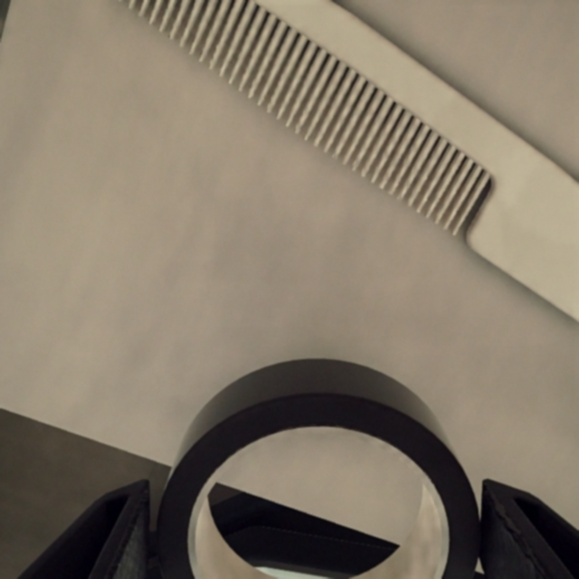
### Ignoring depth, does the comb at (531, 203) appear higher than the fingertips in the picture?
Yes.

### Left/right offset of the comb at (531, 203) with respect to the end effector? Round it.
Around 0.05 meters right.

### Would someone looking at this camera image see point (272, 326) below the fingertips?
No.

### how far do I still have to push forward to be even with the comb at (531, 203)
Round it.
Approx. 0.05 meters.

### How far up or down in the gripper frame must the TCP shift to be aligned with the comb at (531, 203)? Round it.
You need 0.05 meters up.

